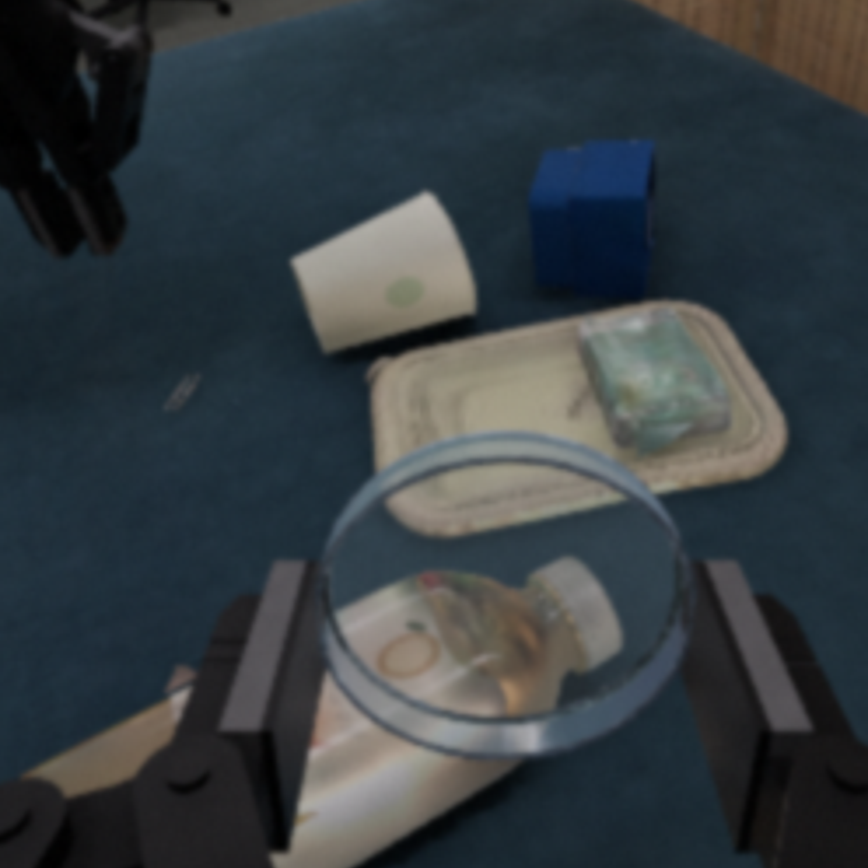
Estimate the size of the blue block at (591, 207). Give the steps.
Real size ≈ 8.6 cm
Opposite edges: (591, 140), (591, 297)
Apparent size = 297 - 140 = 157 px
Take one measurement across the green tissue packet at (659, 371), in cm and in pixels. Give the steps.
Real size ≈ 5.4 cm
Opposite edges: (595, 396), (706, 354)
Apparent size = √((706 - 595)² + (396 - 354)²) = 119 px
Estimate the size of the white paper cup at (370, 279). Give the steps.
Real size ≈ 8.3 cm
Opposite edges: (304, 301), (461, 249)
Apparent size = √((461 - 304)² + (301 - 249)²) = 165 px
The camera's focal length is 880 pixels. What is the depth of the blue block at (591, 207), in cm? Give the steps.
Distance = focal length × real size / apparent size = 880 × 8.6 / 157 = 48.2 cm
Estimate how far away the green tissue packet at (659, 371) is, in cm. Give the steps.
Distance = focal length × real size / apparent size = 880 × 5.4 / 119 = 39.9 cm
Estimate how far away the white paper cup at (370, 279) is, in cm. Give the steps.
Distance = focal length × real size / apparent size = 880 × 8.3 / 165 = 44.3 cm
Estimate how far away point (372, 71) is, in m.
0.780
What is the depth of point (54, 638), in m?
0.356
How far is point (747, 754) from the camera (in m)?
0.112
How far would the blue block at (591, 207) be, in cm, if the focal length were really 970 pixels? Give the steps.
Distance = focal length × real size / apparent size = 970 × 8.6 / 157 = 53.1 cm
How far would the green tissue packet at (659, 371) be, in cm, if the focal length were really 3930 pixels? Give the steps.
Distance = focal length × real size / apparent size = 3930 × 5.4 / 119 = 178.3 cm
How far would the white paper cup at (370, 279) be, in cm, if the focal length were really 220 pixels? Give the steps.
Distance = focal length × real size / apparent size = 220 × 8.3 / 165 = 11.1 cm
